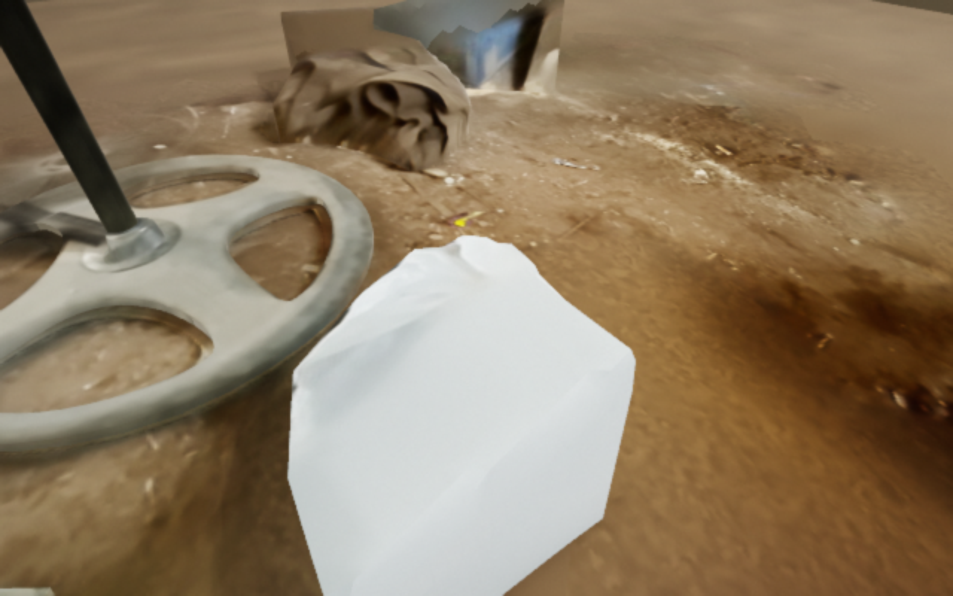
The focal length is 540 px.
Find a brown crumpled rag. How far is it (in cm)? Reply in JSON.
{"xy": [389, 90], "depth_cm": 74.8}
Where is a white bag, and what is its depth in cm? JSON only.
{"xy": [434, 450], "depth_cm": 25.0}
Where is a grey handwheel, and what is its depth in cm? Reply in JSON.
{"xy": [173, 258], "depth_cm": 52.6}
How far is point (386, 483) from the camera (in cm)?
24.3
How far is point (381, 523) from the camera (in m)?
0.228
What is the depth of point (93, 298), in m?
0.487
